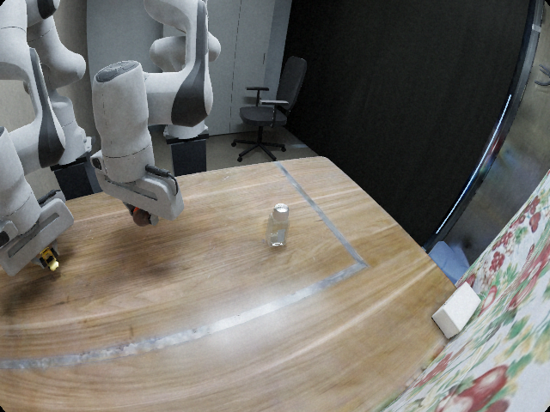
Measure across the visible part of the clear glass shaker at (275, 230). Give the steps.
True size ≈ 4.7 cm
Edge pixels: (266, 228), (287, 233)
Apparent size = √((287 - 266)² + (233 - 228)²) = 22 px
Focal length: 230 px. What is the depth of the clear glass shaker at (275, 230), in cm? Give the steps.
Distance from the camera = focal length · true size / apparent size = 230 · 4.7 / 22 = 49.1 cm
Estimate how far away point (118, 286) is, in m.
0.37
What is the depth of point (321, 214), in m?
0.62
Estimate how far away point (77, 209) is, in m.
0.49
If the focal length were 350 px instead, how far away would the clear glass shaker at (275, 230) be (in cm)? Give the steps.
Distance from the camera = focal length · true size / apparent size = 350 · 4.7 / 22 = 74.8 cm
